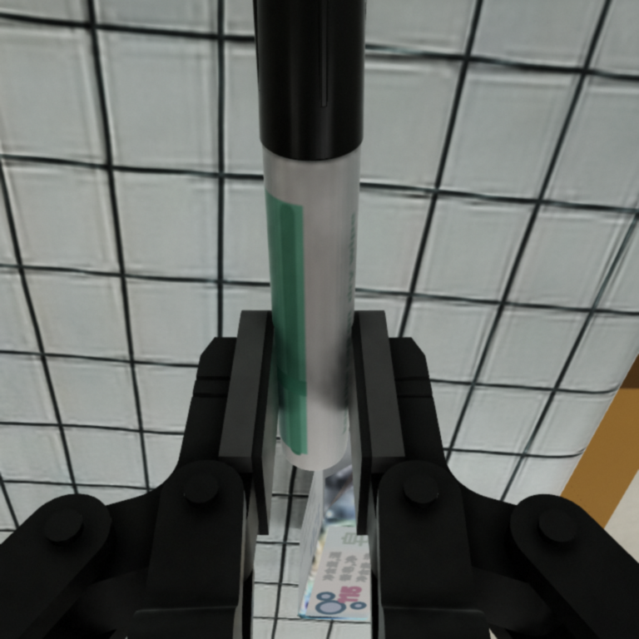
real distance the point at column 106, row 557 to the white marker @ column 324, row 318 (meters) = 0.05
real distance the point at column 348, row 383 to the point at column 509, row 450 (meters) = 0.22
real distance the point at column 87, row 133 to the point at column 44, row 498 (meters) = 0.22
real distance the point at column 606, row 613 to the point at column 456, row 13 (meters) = 0.17
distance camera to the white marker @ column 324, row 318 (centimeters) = 12
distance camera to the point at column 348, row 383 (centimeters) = 14
